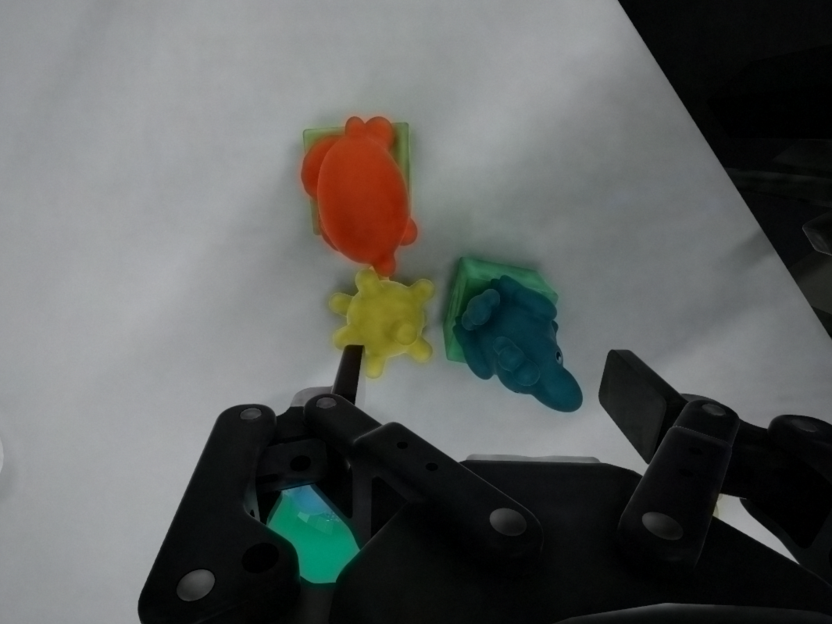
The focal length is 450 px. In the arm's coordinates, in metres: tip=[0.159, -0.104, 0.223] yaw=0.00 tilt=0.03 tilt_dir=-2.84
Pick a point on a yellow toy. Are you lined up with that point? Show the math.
Yellow toy: at (376, 321)
Spot straight below the gripper: (448, 258)
Error right in the image ≈ -0.046 m
Error up in the image ≈ -0.025 m
Image right, in the arm's axes = (cos(yaw), sin(yaw)) = (cos(0.00), sin(0.00)) = (1.000, 0.000)
Image up, in the arm's axes = (-sin(yaw), cos(yaw)) = (0.000, 1.000)
Move = error right × image right + error up × image up = -0.046 × (1.000, 0.000) + (-0.025) × (0.000, 1.000) = (-0.046, -0.025) m
Target = tip + move = (0.159, -0.104) + (-0.046, -0.025) = (0.113, -0.129) m
Length of the move = √((-0.046)² + (-0.025)²) = 0.052 m
Lined up (within 0.02 m)? 0.052 ≥ 0.02, so no
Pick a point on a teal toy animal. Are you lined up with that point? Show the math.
Teal toy animal: at (503, 343)
Spot straight below the gripper: (448, 258)
Error right in the image ≈ 0.017 m
Error up in the image ≈ -0.011 m
Image right, in the arm's axes = (cos(yaw), sin(yaw)) = (cos(0.00), sin(0.00)) = (1.000, 0.000)
Image up, in the arm's axes = (-sin(yaw), cos(yaw)) = (0.000, 1.000)
Move = error right × image right + error up × image up = 0.017 × (1.000, 0.000) + (-0.011) × (0.000, 1.000) = (0.017, -0.011) m
Target = tip + move = (0.159, -0.104) + (0.017, -0.011) = (0.176, -0.115) m
Length of the move = √(0.017² + (-0.011)²) = 0.02025 m
Lined up (within 0.02 m)? 0.02025 ≥ 0.02, so no
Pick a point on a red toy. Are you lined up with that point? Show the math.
Red toy: at (356, 172)
Spot straight below the gripper: (448, 258)
Error right in the image ≈ -0.048 m
Error up in the image ≈ 0.064 m
Image right, in the arm's axes = (cos(yaw), sin(yaw)) = (cos(0.00), sin(0.00)) = (1.000, 0.000)
Image up, in the arm's axes = (-sin(yaw), cos(yaw)) = (0.000, 1.000)
Move = error right × image right + error up × image up = -0.048 × (1.000, 0.000) + 0.064 × (0.000, 1.000) = (-0.048, 0.064) m
Target = tip + move = (0.159, -0.104) + (-0.048, 0.064) = (0.111, -0.040) m
Length of the move = √((-0.048)² + 0.064²) = 0.080 m
Lined up (within 0.02 m)? 0.080 ≥ 0.02, so no
